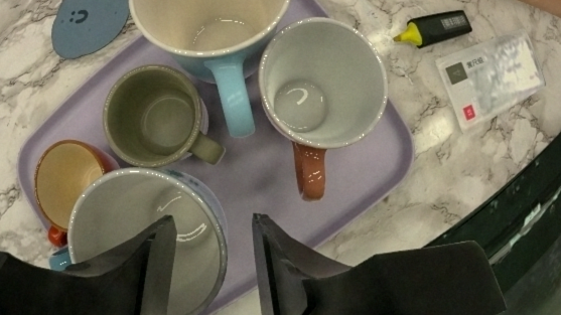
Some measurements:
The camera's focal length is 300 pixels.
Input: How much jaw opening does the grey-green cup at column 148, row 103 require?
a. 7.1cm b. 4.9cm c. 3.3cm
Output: a
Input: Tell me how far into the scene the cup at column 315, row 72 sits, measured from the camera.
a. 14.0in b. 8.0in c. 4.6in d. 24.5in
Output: b
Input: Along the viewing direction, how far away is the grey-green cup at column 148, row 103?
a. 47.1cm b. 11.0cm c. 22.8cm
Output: c
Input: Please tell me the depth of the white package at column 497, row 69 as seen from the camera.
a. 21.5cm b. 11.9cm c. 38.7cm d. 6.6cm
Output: a
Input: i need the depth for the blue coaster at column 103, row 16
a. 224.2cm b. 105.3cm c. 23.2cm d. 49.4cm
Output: c
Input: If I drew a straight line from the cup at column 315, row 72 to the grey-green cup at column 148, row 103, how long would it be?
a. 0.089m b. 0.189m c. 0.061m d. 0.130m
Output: d
